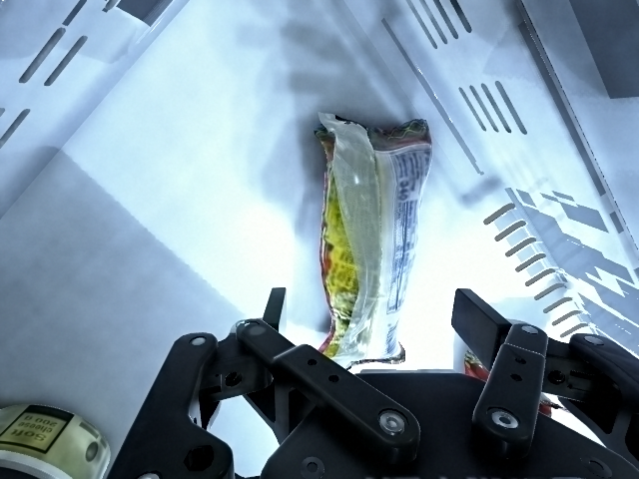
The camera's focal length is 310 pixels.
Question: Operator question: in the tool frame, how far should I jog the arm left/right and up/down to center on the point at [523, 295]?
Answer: 12.9cm right, 2.7cm down

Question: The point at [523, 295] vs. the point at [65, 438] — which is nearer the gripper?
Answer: The point at [523, 295]

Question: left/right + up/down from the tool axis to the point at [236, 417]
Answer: 9.5cm left, 14.4cm down

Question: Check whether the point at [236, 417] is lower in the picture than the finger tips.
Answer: Yes

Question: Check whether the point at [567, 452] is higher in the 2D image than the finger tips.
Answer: No

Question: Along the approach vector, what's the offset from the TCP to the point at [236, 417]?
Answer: About 6.5cm

